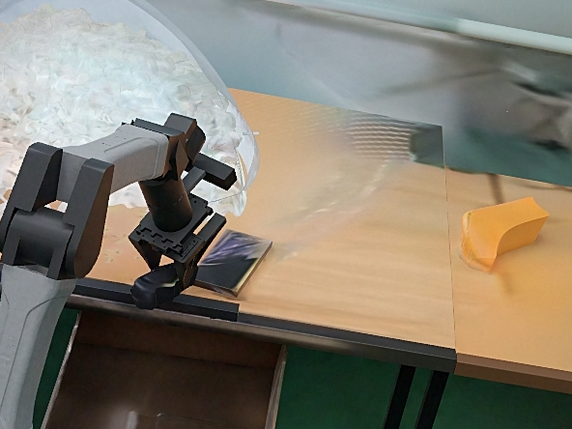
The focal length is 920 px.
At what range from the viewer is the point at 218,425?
157.5cm

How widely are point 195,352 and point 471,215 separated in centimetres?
55.6

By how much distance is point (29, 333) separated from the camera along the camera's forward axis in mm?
979

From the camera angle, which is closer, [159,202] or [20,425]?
[20,425]

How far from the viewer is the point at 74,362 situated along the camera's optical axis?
1640mm

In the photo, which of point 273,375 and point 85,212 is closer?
point 85,212

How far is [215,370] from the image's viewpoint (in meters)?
1.67

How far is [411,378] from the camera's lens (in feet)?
5.94

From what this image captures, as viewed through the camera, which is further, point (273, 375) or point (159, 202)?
point (273, 375)

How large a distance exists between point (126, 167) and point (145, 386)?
0.64 m

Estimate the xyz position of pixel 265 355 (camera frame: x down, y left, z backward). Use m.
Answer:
(0.255, 0.037, -1.671)

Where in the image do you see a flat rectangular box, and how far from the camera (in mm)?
(234, 269), 1517 mm

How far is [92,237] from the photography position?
99.4 centimetres

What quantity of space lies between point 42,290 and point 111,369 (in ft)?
2.28

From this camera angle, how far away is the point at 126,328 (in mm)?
1651

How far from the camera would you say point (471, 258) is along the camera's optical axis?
1.62m

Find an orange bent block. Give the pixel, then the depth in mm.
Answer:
(495, 221), 1644 mm

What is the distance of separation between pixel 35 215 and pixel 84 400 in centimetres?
67.4

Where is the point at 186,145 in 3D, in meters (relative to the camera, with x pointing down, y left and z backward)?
(-0.093, 0.133, -1.263)
